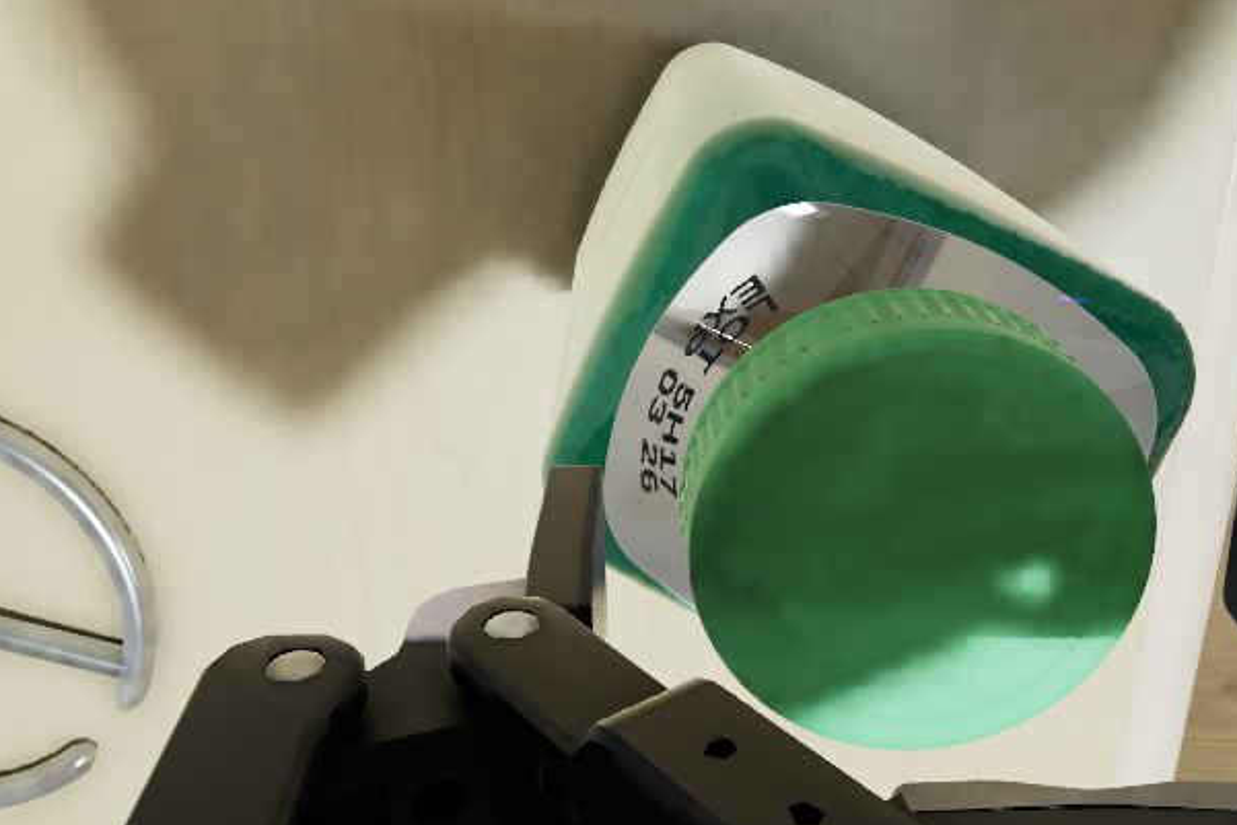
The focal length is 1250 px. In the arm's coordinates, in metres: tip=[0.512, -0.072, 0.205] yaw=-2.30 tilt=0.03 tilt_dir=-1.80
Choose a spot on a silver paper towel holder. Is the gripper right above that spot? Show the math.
Silver paper towel holder: at (48, 463)
Where the gripper would land: (767, 227)
Offset right in the image ≈ -0.200 m
Offset up in the image ≈ -0.062 m
Image right, in the arm's axes = (cos(yaw), sin(yaw)) = (cos(-2.30), sin(-2.30)) = (-0.666, -0.746)
Image up, in the arm's axes = (-sin(yaw), cos(yaw)) = (0.746, -0.666)
Move = offset right × image right + offset up × image up = -0.200 × (-0.666, -0.746) + (-0.062) × (0.746, -0.666) = (0.087, 0.190) m
Target = tip + move = (0.512, -0.072) + (0.087, 0.190) = (0.599, 0.118) m
Length of the move = √(0.087² + 0.190²) = 0.209 m
Lined up (within 0.02 m)? 0.209 ≥ 0.02, so no
